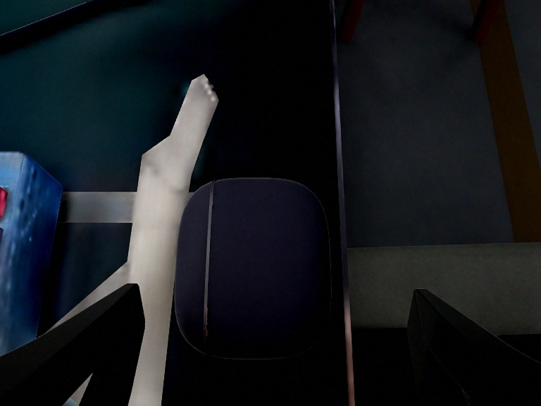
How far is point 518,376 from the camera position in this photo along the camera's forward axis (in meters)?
0.069

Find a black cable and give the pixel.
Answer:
[36,30]

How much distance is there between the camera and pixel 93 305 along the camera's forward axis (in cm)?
9.6

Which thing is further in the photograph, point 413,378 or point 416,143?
point 416,143

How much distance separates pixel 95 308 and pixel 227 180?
0.211ft

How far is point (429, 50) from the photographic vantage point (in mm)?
1117

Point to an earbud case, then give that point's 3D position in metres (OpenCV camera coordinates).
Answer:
(256,242), at (-0.004, 0.012, 0.135)

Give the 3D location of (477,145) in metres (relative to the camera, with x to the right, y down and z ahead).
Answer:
(0.464, -0.129, 1.026)

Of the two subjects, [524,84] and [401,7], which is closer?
[524,84]

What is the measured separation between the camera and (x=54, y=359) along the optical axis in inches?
2.89

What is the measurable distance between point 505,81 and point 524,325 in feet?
2.068

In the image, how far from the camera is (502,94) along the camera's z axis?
107.2 cm

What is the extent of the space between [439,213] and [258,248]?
91.0 centimetres

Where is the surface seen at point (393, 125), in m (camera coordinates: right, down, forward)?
(0.281, -0.178, 1.044)

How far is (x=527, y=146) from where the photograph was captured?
1024mm

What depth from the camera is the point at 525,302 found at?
718 millimetres

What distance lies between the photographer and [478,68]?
109.8 cm

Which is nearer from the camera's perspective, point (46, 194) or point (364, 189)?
point (46, 194)

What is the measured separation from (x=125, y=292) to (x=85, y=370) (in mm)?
23
